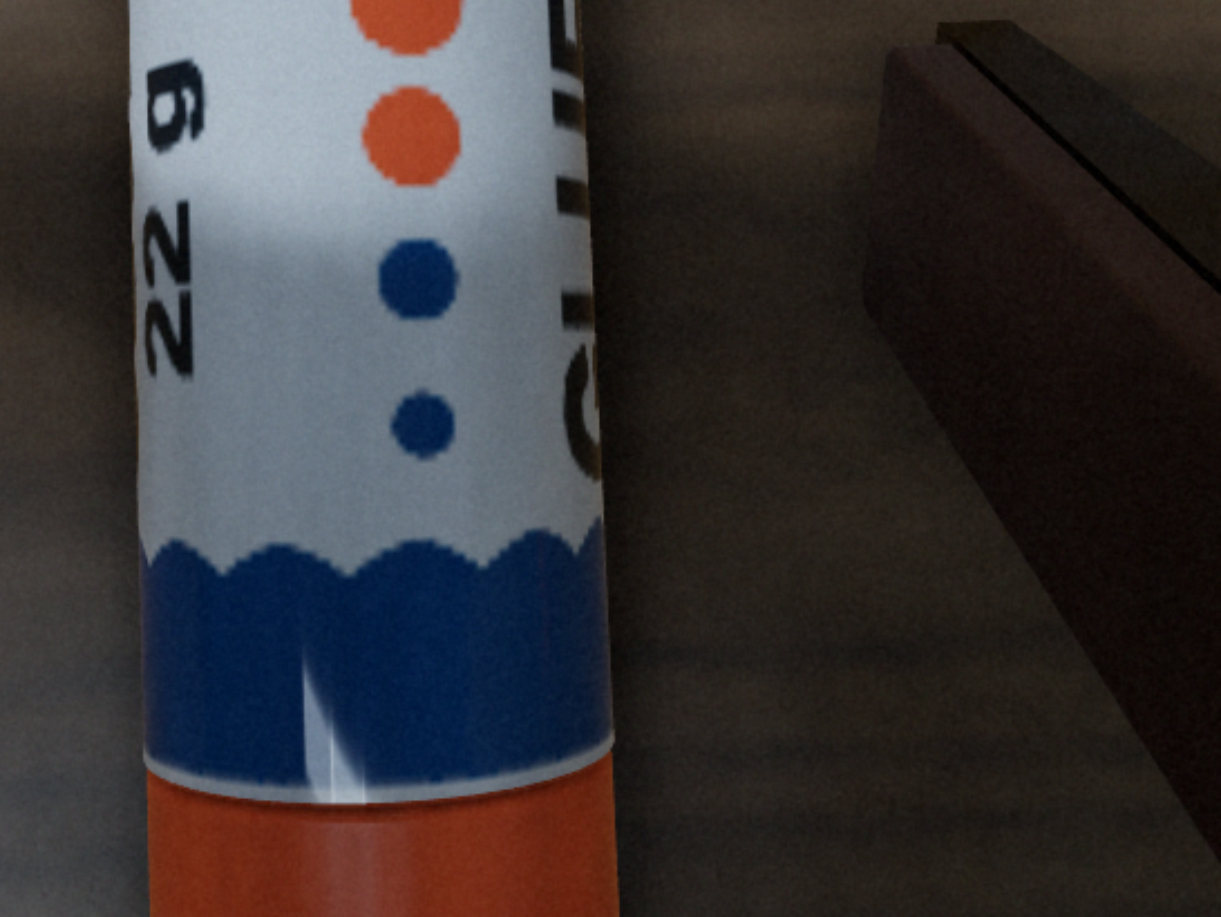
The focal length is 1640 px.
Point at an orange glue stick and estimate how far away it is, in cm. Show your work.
Position in the image: (285, 528)
Opposite edges: (134, 354), (594, 340)
Span in pixels = sqrt((594 - 134)^2 + (354 - 340)^2) = 460 px
Actual span: about 2.6 cm
Depth = focal length * actual span / span in pixels = 1640 * 2.6 / 460 = 9.3 cm
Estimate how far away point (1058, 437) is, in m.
0.065
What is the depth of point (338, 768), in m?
0.083
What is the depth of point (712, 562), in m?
0.112
